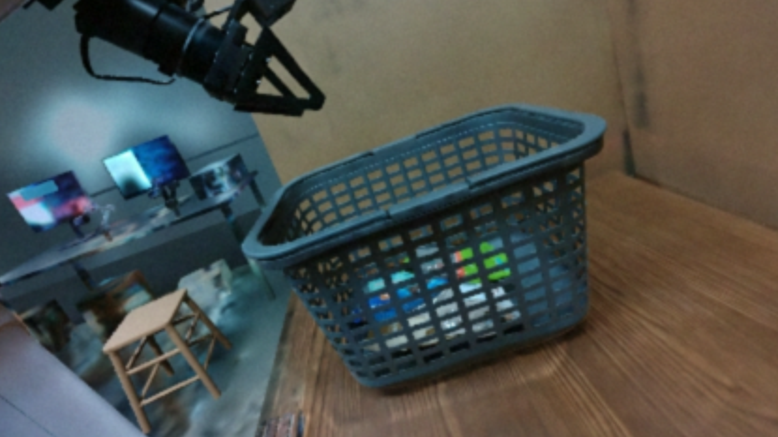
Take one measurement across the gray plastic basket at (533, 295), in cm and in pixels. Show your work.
Physical size ≈ 36.3 cm
Edge pixels: (407, 136), (483, 359)
Apparent size = √((483 - 407)² + (359 - 136)²) = 236 px
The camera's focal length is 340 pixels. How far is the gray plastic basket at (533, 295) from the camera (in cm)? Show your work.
Distance = focal length × physical size / apparent size = 340 × 36.3 / 236 = 52.3 cm
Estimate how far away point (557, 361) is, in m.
0.43
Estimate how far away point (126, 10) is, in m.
0.28
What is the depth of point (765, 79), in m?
0.44
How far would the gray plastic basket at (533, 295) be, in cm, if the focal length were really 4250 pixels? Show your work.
Distance = focal length × physical size / apparent size = 4250 × 36.3 / 236 = 653.7 cm
